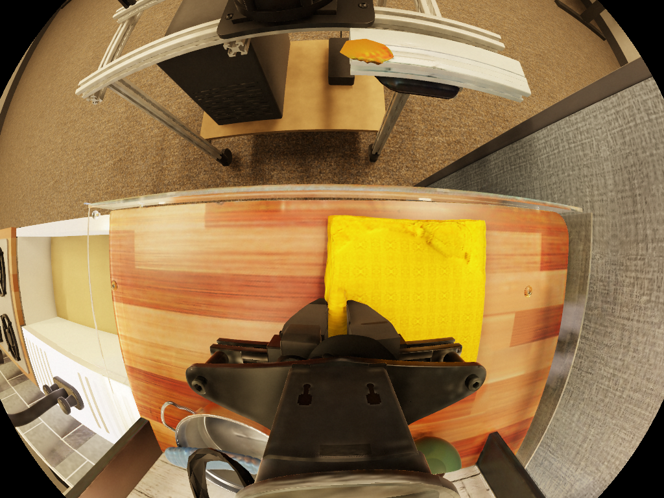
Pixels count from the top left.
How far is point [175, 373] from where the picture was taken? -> about 15.4 centimeters
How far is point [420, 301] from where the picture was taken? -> about 14.2 centimeters
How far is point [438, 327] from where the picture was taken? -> about 14.3 centimeters
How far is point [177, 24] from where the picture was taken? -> about 22.9 centimeters
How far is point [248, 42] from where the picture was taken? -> about 18.1 centimeters
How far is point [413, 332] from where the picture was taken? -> about 14.3 centimeters
